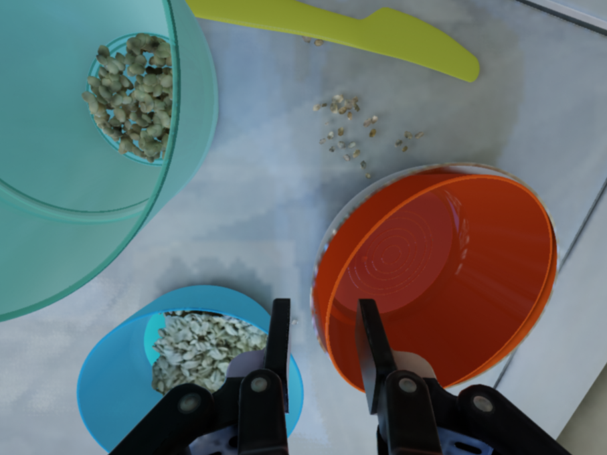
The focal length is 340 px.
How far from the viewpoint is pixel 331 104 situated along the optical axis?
0.190 meters

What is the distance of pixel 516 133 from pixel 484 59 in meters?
0.049

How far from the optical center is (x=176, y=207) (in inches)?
7.76

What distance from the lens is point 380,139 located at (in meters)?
0.200

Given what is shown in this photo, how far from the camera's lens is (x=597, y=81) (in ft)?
0.684

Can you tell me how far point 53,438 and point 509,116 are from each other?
37.7 cm

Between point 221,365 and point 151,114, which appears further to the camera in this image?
point 221,365

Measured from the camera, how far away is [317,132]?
194mm

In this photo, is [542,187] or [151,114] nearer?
[151,114]

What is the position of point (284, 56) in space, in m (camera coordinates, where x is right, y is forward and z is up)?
(-0.010, 0.182, 0.090)

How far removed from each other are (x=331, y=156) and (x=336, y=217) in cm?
5.4

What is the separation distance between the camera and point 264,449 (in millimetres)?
77

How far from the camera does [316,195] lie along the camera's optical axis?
0.670 feet

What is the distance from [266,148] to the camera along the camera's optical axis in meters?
0.193

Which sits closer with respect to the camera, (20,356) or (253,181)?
(253,181)

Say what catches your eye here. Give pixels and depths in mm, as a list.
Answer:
- yellow utensil (260, 12): 169 mm

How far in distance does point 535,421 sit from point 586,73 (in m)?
0.281

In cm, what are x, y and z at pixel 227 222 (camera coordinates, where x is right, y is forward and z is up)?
(-4.5, 20.3, 0.3)
